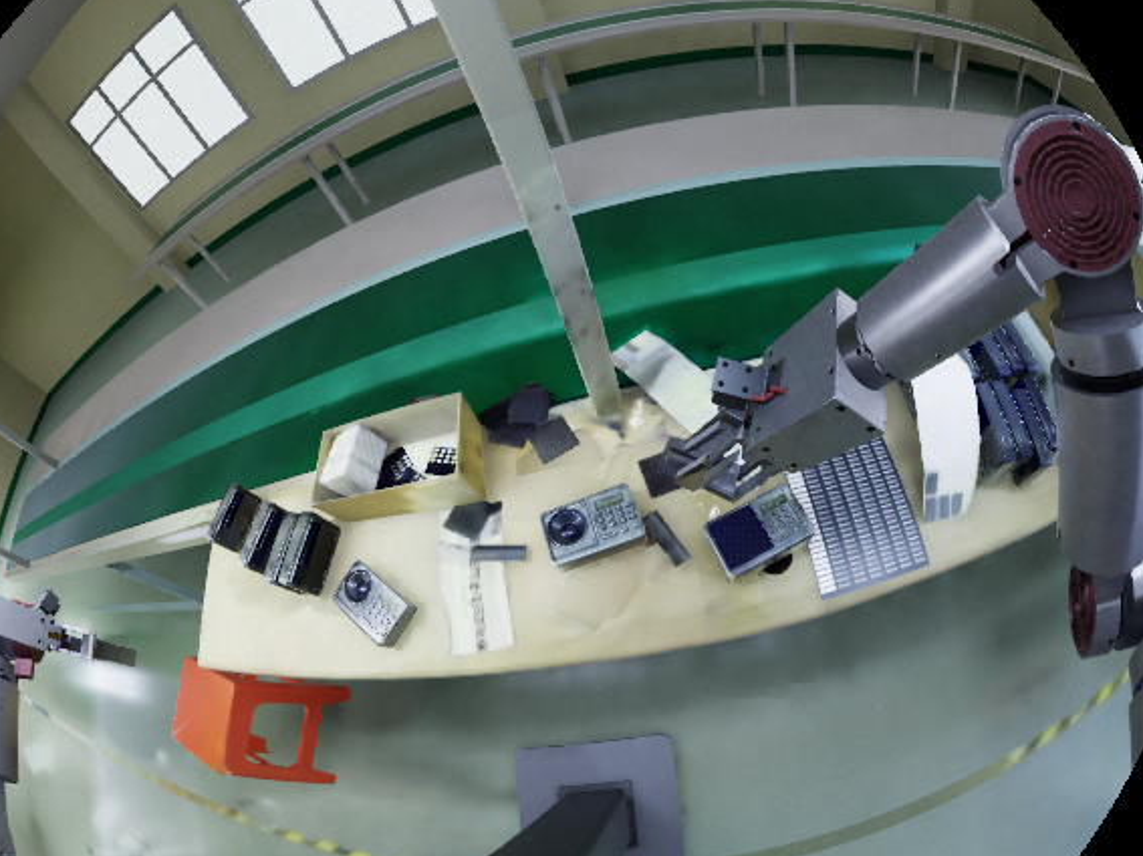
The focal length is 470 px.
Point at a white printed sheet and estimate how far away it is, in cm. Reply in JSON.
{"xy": [480, 587], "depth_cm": 54.5}
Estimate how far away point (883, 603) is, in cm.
98.1
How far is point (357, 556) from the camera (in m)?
0.621
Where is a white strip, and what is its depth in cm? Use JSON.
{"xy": [942, 458], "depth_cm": 39.2}
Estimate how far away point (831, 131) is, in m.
0.791
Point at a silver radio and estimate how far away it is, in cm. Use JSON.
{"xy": [597, 522], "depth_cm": 50.8}
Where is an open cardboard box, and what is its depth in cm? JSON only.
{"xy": [426, 494], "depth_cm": 57.2}
